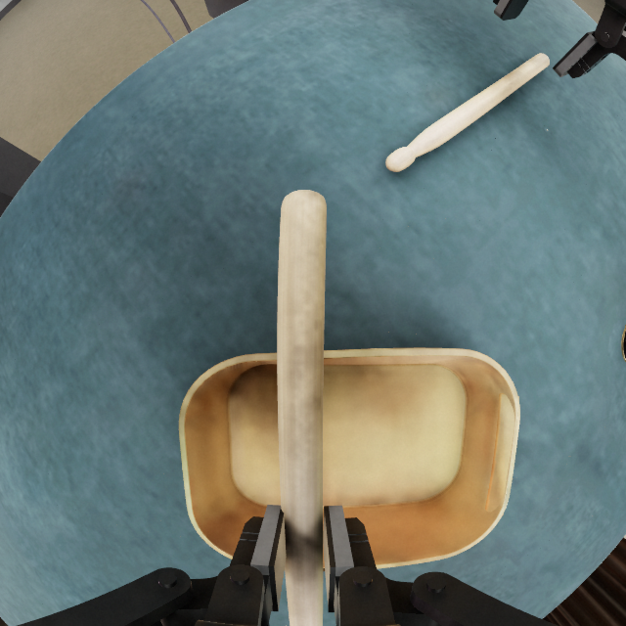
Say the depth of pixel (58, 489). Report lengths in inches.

7.2

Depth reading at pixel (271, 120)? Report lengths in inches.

7.5

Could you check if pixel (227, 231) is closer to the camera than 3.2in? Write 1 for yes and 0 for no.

0

